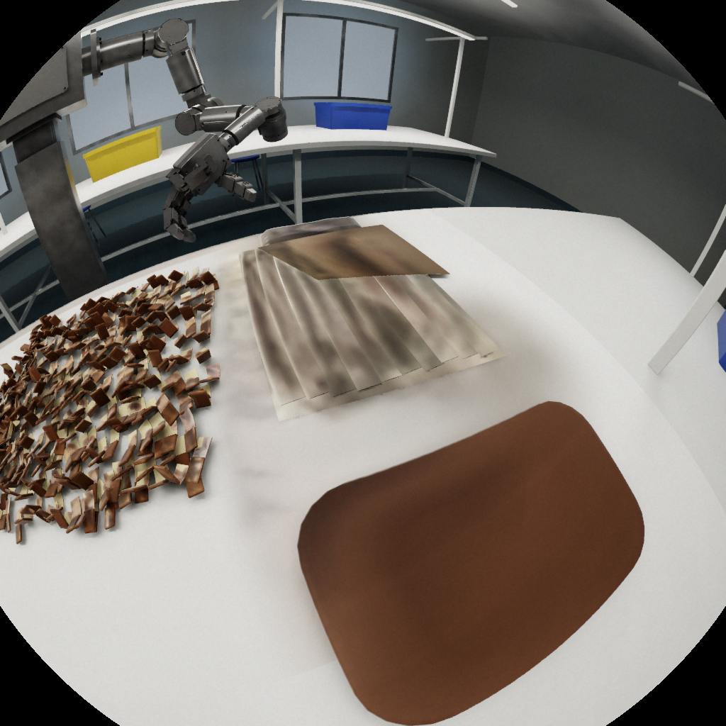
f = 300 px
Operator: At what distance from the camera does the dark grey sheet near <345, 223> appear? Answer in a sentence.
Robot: In this image, the depth of the dark grey sheet near <345, 223> is roughly 20.7 in.
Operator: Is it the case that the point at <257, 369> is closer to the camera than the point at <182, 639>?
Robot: No.
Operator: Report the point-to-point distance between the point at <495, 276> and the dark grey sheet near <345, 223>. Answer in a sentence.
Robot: A string stretched from the point at <495, 276> to the dark grey sheet near <345, 223> would measure 11.4 in.
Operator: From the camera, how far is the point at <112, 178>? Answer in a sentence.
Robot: The estimated depth of the point at <112, 178> from the camera is 44.4 in.
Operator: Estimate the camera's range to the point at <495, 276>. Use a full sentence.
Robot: The distance between the camera and the point at <495, 276> comes out to 18.2 in.
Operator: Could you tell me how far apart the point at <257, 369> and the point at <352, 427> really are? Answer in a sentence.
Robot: The actual distance between the point at <257, 369> and the point at <352, 427> is close to 4.6 in.
